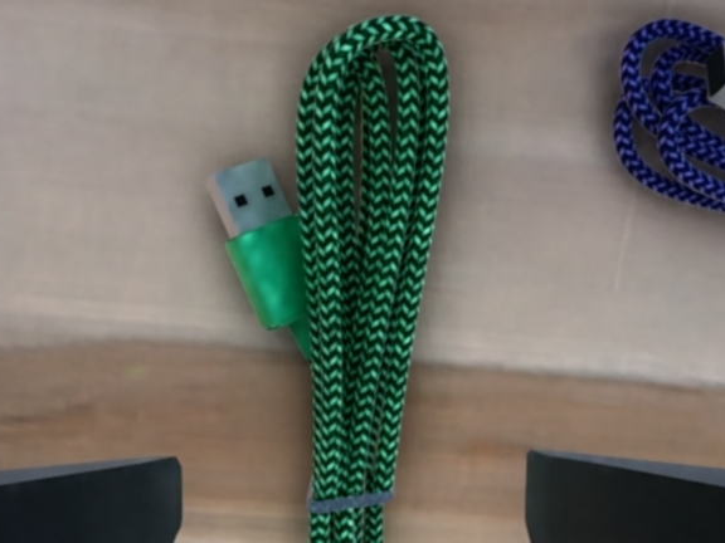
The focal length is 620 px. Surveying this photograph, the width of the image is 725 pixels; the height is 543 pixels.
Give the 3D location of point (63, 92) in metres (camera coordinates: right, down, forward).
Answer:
(-0.057, -0.034, 0.121)

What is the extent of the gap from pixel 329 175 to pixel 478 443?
0.220 ft

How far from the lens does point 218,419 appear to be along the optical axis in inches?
5.15

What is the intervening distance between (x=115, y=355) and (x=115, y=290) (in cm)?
1.3

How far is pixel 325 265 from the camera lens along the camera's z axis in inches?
4.25

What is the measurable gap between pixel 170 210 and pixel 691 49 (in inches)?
4.14

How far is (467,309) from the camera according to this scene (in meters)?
0.13

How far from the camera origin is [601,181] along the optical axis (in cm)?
12.3

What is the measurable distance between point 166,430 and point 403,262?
61 mm

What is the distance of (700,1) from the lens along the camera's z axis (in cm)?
11.7

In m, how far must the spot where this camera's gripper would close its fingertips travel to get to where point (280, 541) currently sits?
0.06

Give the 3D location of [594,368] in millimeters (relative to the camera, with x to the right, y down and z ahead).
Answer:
(49, 21, 129)

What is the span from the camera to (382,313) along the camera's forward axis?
115mm

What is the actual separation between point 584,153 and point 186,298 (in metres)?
0.09

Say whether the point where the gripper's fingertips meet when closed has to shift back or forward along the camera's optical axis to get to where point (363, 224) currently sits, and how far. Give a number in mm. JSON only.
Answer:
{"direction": "forward", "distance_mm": 33}

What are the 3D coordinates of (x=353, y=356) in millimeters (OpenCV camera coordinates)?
(-2, 16, 119)

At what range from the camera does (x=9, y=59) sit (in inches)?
4.71

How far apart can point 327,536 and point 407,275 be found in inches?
2.03

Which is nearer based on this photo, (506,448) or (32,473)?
(32,473)

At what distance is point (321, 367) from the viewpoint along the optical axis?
11.3 centimetres

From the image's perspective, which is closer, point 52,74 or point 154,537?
point 154,537

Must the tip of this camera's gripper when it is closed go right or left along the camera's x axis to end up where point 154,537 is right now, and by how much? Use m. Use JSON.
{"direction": "left", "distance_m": 0.024}

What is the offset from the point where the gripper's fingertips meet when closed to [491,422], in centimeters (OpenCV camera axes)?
(3.0, 0.4, 4.4)

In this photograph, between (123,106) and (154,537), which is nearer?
(154,537)

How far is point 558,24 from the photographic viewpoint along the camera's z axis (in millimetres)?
118
